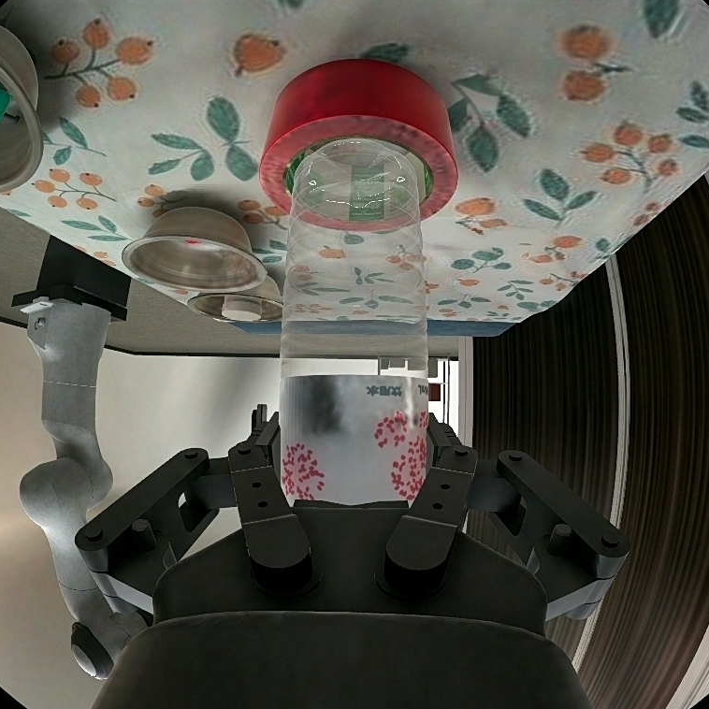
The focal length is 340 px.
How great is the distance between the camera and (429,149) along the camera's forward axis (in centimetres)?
13.0

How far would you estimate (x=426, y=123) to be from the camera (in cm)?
12.1

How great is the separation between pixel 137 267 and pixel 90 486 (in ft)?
1.500

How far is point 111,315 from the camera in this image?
0.530 metres

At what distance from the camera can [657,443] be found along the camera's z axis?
381 mm

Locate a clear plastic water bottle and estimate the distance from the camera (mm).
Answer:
(367, 397), 117 mm

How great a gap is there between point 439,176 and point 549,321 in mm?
863

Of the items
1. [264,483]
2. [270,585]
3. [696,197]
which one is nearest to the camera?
[270,585]

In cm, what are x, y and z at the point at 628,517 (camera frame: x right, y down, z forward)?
(54.2, 32.2, 47.2)

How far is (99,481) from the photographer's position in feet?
1.613

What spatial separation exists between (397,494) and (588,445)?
787mm

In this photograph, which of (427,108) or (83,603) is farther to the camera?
(83,603)

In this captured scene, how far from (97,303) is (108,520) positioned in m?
0.596

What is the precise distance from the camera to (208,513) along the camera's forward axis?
102mm

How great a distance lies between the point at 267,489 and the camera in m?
0.081

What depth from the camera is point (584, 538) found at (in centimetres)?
6.1

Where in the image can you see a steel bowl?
[165,244]

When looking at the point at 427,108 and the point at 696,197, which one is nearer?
the point at 427,108

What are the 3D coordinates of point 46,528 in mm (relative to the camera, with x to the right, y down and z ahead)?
(-507, 285, 348)

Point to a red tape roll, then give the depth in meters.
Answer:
(358, 100), 0.114 meters
